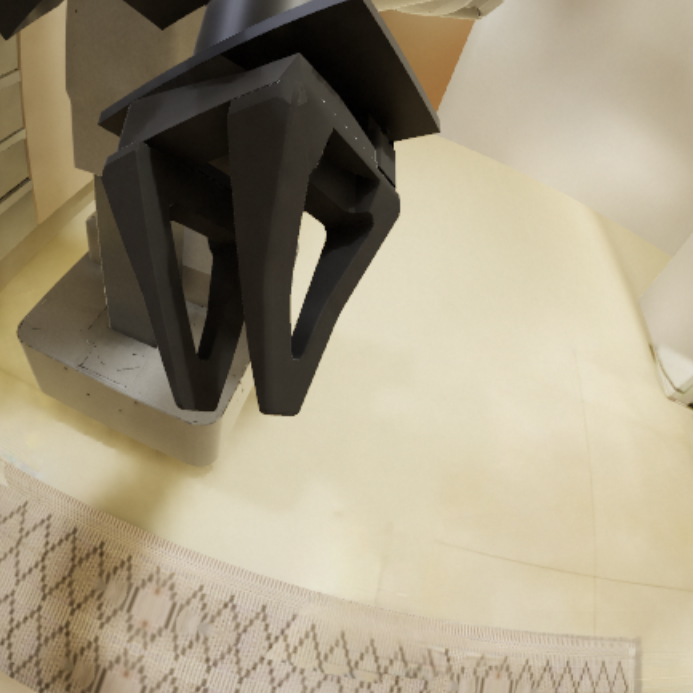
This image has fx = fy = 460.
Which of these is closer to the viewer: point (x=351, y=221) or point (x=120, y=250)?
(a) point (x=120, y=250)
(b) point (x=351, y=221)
b
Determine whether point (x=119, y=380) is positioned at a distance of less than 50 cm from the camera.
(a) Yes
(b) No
b
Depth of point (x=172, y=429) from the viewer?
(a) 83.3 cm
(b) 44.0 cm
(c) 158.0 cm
a
